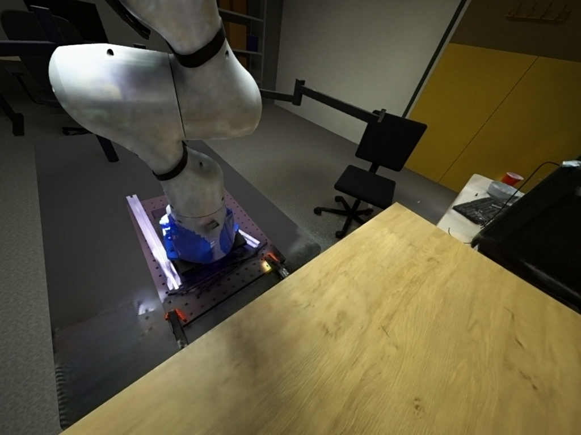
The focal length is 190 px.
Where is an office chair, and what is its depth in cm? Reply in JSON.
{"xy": [382, 192], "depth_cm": 160.0}
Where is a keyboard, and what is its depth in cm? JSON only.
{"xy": [484, 206], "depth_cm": 116.4}
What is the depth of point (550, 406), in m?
0.335
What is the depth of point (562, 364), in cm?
39.3
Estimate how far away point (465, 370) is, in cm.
35.4
